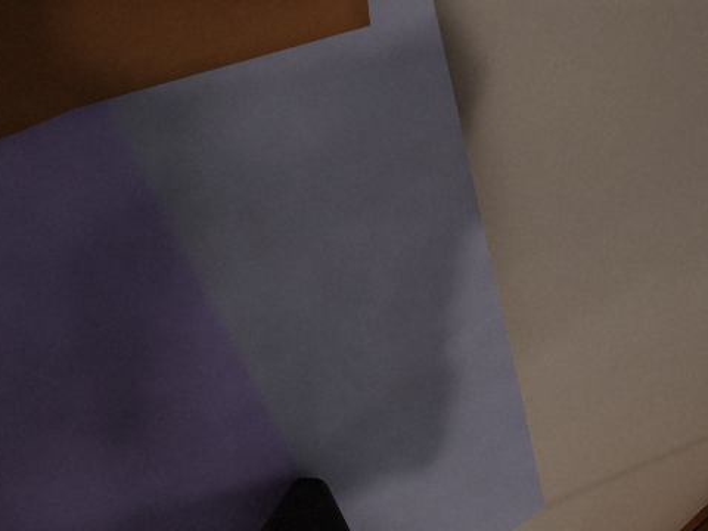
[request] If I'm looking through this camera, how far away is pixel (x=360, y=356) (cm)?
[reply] 10.7 centimeters.
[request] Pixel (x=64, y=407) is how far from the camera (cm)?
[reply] 8.9 centimeters.
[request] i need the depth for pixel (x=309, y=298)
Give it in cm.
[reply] 9.9 centimeters.
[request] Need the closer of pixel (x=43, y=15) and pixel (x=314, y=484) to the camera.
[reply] Pixel (x=43, y=15).
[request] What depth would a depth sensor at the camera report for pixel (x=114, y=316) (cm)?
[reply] 8.7 centimeters.
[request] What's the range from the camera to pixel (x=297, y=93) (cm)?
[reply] 8.6 centimeters.
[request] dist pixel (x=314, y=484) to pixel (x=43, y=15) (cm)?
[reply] 6.9 centimeters.
